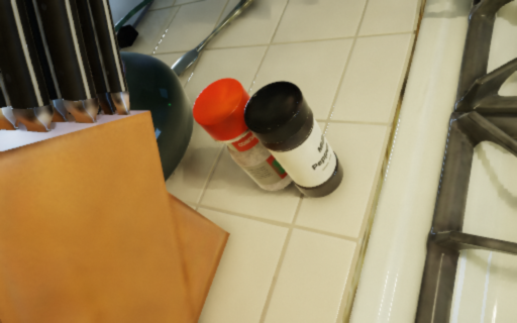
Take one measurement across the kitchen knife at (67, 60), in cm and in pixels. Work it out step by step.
Physical size ≈ 1.9 cm
Edge pixels: (54, 64), (87, 56)
Size in the image = √((87 - 54)² + (64 - 56)²) = 34 px
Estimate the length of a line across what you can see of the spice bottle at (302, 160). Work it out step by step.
Physical size ≈ 3.9 cm
Edge pixels: (287, 172), (328, 143)
Size in the image = √((328 - 287)² + (172 - 143)²) = 50 px
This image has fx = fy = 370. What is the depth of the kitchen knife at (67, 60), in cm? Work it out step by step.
Distance = focal length × physical size / size in the image = 370 × 1.9 / 34 = 20.7 cm
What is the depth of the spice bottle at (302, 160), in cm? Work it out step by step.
Distance = focal length × physical size / size in the image = 370 × 3.9 / 50 = 28.9 cm
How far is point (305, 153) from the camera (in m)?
0.269
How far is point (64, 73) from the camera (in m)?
0.221
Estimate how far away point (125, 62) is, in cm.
39.7
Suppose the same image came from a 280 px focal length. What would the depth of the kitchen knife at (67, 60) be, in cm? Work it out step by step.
Distance = focal length × physical size / size in the image = 280 × 1.9 / 34 = 15.6 cm
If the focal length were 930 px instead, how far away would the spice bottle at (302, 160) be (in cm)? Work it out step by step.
Distance = focal length × physical size / size in the image = 930 × 3.9 / 50 = 72.5 cm
